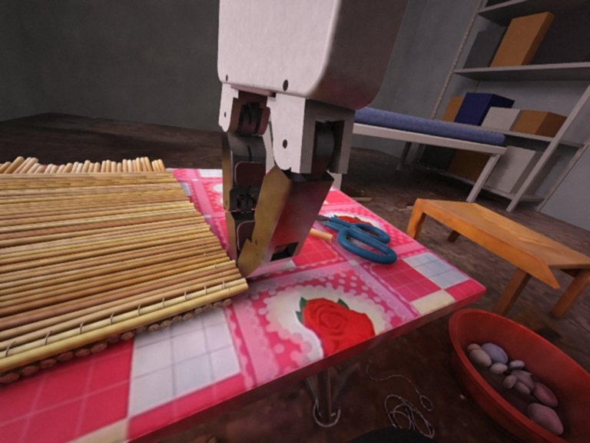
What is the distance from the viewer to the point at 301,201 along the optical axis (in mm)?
143

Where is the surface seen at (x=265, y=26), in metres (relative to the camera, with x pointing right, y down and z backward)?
(-0.017, -0.110, -0.127)

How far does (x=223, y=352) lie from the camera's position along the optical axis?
16.0cm

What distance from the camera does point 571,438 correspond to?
405mm

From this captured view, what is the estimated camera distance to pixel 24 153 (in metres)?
1.180

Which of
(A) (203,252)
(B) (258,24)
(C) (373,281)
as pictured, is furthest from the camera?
(C) (373,281)

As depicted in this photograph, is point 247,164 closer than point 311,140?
No

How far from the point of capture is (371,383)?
17.90 inches

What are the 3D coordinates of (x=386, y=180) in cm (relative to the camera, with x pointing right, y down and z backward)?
(78.8, -35.3, -193.7)

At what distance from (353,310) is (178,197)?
0.906 ft

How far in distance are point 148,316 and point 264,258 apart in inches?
3.55

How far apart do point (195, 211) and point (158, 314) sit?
0.535 feet

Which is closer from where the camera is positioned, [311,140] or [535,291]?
[311,140]

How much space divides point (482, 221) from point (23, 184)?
45.06 inches

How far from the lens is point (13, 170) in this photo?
33.6 centimetres

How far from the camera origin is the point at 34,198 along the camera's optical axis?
266 millimetres

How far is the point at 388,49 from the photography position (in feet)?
0.345
